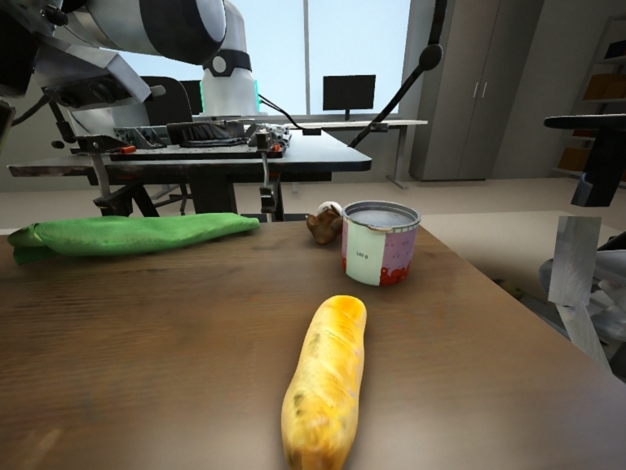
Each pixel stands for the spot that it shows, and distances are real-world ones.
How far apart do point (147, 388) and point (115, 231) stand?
7.31 inches

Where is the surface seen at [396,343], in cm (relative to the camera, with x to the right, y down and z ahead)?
(5.3, 6.8, 15.6)

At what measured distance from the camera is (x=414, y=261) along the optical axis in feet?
0.804

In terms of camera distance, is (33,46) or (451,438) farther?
(33,46)

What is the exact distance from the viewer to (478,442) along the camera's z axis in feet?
0.354

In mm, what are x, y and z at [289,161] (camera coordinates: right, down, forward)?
(-39, -124, 414)

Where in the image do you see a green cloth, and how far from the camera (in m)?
(124,232), 0.253 m

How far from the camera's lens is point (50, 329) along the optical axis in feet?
0.553

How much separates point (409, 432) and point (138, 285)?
22.4cm

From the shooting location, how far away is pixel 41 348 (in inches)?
6.06

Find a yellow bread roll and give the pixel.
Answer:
(309, 439)

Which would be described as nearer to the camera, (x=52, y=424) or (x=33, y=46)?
(x=52, y=424)

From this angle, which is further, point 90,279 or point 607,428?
point 90,279

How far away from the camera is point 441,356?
0.147m

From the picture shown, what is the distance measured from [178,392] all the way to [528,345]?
20.7cm

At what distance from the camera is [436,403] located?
123mm

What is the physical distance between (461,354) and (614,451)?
61mm

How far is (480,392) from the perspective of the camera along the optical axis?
128 mm

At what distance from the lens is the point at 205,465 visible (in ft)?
0.332
